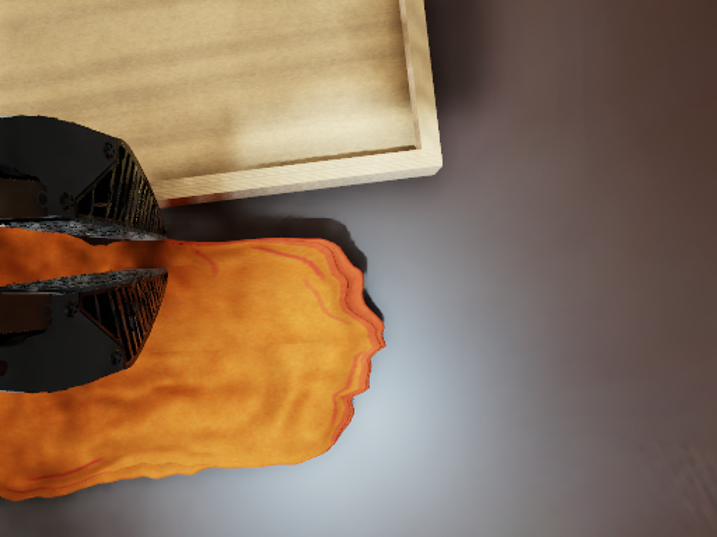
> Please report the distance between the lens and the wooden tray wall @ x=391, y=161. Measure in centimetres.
Looks like 21.5 centimetres.
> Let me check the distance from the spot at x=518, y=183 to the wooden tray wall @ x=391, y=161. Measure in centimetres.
I get 6.8 centimetres.
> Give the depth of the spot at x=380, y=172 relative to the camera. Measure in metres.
It's 0.215 metres away.
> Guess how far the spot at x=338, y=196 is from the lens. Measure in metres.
Maybe 0.240 metres.
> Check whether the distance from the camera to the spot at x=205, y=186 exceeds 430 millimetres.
No
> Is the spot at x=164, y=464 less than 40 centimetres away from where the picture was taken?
Yes
